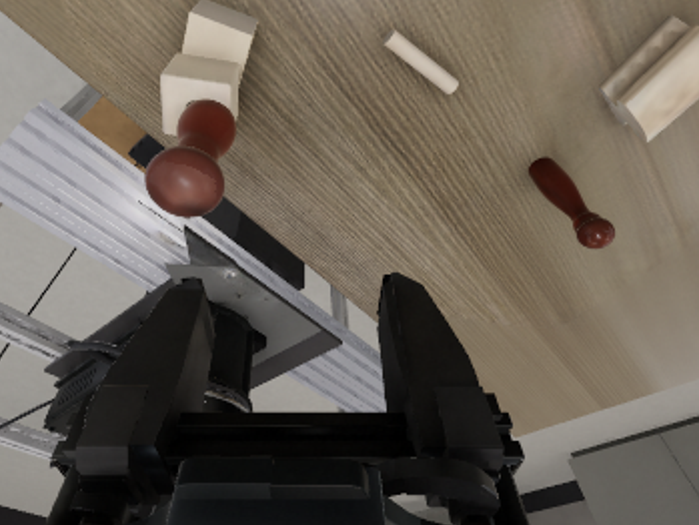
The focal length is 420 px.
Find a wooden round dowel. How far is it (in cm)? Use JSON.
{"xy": [395, 41], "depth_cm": 21.6}
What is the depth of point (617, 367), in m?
0.424
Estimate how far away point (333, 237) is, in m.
0.310
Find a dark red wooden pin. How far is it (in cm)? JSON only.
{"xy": [547, 173], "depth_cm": 25.7}
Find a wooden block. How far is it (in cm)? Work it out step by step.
Position in the image: (663, 79)
Edges: (641, 42), (692, 103)
Span in pixels = √((692 − 641)² + (103 − 42)²) = 80 px
Actual span ≈ 4.1 cm
Distance from the camera = focal length × actual span / span in pixels = 420 × 4.1 / 80 = 21.5 cm
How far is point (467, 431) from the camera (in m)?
0.084
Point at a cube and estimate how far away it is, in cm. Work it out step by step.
Position in the image: (221, 79)
Edges: (160, 95), (237, 95)
Span in pixels = 237 − 160 = 77 px
Actual span ≈ 3.3 cm
Distance from the camera = focal length × actual span / span in pixels = 420 × 3.3 / 77 = 18.0 cm
